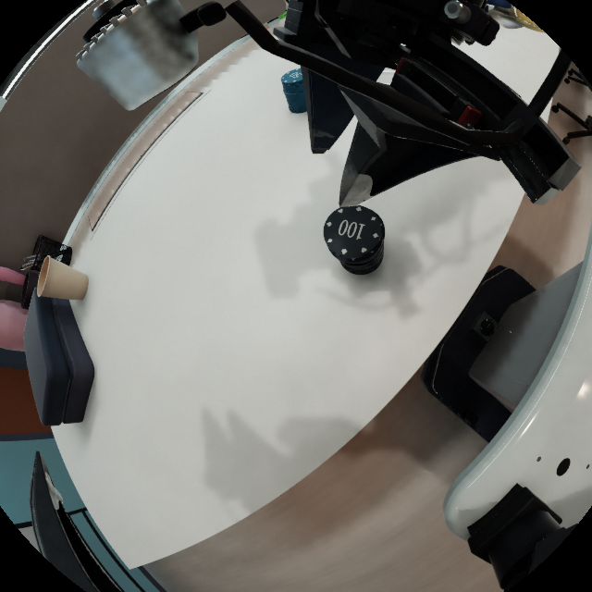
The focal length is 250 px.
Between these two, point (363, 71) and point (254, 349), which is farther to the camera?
point (254, 349)

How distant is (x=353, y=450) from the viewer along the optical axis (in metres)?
0.813

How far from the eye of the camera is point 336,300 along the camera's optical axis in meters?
0.202

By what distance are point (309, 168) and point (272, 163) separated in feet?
0.159

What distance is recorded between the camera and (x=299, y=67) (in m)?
0.297

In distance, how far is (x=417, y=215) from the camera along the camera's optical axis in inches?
7.58

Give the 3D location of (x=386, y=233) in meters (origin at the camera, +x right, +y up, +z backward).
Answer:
(0.077, 0.053, -0.199)

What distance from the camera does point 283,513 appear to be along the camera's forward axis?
2.709ft

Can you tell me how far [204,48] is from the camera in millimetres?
363

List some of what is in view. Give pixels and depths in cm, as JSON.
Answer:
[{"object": "black chip", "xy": [344, 224], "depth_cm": 15.8}, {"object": "beige paper cup", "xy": [56, 283], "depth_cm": 28.6}, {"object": "dark blue case", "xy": [42, 319], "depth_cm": 27.6}, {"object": "flat rectangular panel", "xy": [94, 214], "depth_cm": 41.0}]

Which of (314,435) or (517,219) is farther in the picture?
(517,219)

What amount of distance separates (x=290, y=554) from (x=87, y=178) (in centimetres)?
164.9

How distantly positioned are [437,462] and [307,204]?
1005 mm

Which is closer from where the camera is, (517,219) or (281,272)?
(281,272)

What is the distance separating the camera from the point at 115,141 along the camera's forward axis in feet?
1.291

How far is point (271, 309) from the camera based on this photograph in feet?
0.719

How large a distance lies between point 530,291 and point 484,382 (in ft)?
1.372

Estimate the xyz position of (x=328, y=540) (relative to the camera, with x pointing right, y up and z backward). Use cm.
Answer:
(14.7, -109.5, -73.0)
